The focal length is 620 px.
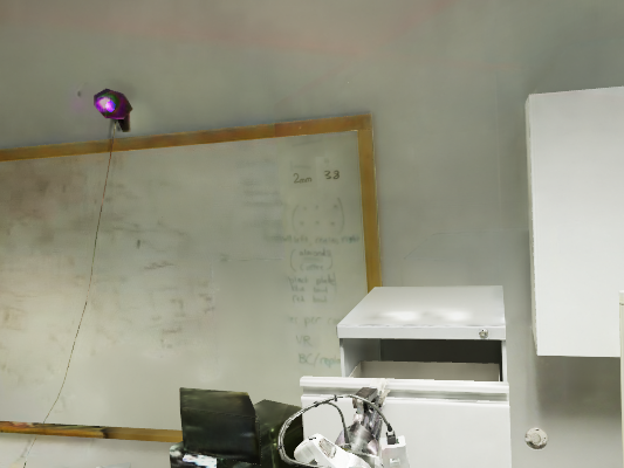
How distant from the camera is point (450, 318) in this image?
1.429m

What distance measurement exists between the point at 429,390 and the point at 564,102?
3.329 feet

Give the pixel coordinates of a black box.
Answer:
(224, 421)

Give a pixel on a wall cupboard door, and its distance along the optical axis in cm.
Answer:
(603,240), 171.8 cm

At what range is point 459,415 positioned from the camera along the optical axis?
1089 mm

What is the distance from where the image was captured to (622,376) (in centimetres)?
120.3

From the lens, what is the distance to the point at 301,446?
38.21 inches

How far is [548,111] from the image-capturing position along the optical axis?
67.78 inches

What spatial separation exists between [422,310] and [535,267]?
0.460m

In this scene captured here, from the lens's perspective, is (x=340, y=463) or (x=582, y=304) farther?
(x=582, y=304)

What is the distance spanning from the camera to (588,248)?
5.682ft

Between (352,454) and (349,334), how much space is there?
0.483m

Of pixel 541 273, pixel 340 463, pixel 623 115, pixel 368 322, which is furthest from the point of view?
pixel 541 273

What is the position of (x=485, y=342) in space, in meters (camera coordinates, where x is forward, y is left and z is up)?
(1.809, -0.510, -0.319)

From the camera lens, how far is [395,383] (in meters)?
1.119

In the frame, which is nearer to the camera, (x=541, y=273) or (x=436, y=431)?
(x=436, y=431)

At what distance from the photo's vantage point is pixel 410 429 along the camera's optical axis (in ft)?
3.668

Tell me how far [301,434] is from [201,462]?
41.3 cm

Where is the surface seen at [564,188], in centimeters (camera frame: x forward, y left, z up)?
(173.2, -71.5, 12.7)
